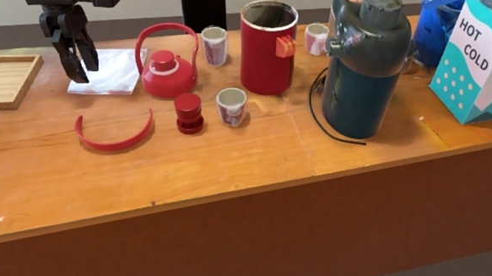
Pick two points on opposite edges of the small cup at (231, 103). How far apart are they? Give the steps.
Actual span ≈ 8.9 cm
Opposite edges: (231, 87), (231, 126)
Apparent span = 126 − 87 = 39 px
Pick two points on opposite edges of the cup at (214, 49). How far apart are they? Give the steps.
Actual span ≈ 10.8 cm
Opposite edges: (214, 26), (214, 67)
Apparent span = 67 − 26 = 41 px
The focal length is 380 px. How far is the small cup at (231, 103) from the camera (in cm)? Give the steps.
Distance from the camera = focal length × actual span ÷ apparent span = 380 × 8.9 ÷ 39 = 86.7 cm
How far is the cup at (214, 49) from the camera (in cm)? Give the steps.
Distance from the camera = focal length × actual span ÷ apparent span = 380 × 10.8 ÷ 41 = 100.1 cm
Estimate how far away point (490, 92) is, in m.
0.866
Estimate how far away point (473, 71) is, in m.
0.863
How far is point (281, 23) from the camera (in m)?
0.946
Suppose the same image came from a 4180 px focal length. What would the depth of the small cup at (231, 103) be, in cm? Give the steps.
Distance from the camera = focal length × actual span ÷ apparent span = 4180 × 8.9 ÷ 39 = 953.9 cm
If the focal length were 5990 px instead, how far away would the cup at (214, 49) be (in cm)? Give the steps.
Distance from the camera = focal length × actual span ÷ apparent span = 5990 × 10.8 ÷ 41 = 1577.9 cm
